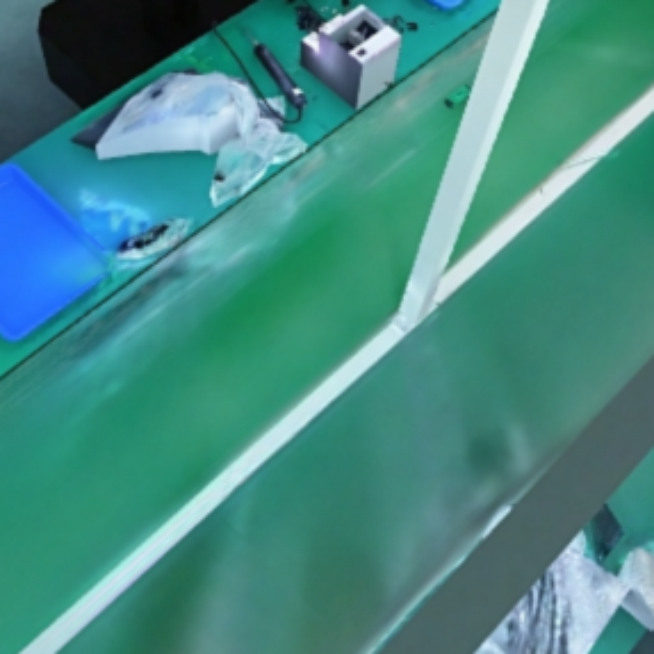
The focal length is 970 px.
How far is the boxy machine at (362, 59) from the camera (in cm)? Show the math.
True size ~ 19.5 cm
Edge pixels: (321, 25), (389, 82)
Size in the image = sqrt((389 - 321)**2 + (82 - 25)**2) = 89 px
Distance = focal length * true size / size in the image = 970 * 19.5 / 89 = 212.5 cm
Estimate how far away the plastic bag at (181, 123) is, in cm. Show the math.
True size ~ 35.7 cm
Edge pixels: (127, 101), (279, 163)
Size in the image = sqrt((279 - 127)**2 + (163 - 101)**2) = 164 px
Distance = focal length * true size / size in the image = 970 * 35.7 / 164 = 211.2 cm
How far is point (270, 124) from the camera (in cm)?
206.9
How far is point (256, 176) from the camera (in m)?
1.97
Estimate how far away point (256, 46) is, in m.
2.19
